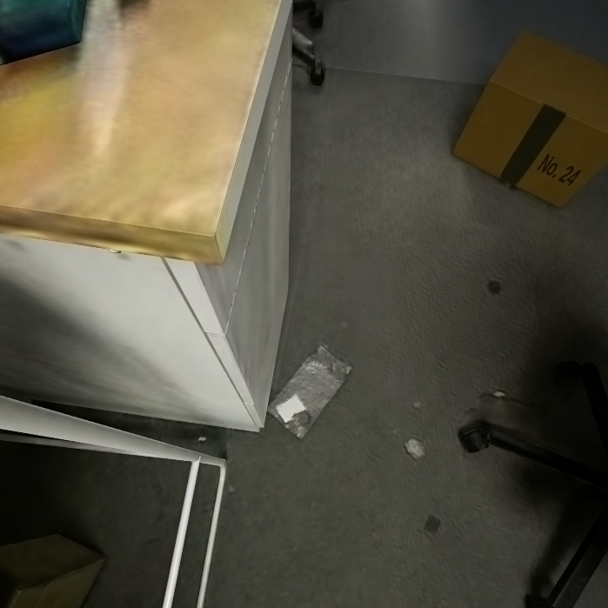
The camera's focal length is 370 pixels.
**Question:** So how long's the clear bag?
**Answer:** 24.1 cm

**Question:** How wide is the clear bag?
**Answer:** 12.2 cm

